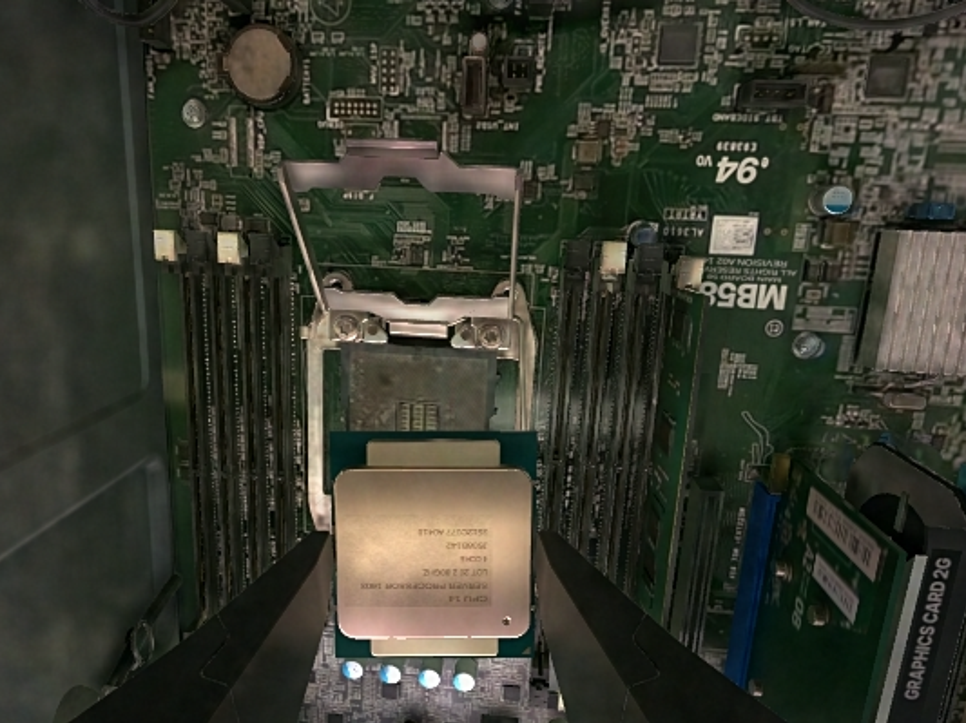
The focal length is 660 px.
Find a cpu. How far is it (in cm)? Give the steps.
Position in the image: (441, 526)
Edges: (434, 431), (434, 657)
Size in pixels = 657 - 431 = 226 px
Physical size ≈ 5.1 cm
Distance = focal length × physical size / size in pixels = 660 × 5.1 / 226 = 14.9 cm
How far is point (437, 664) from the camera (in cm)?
24.1
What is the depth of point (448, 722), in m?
0.25
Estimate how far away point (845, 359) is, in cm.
20.5
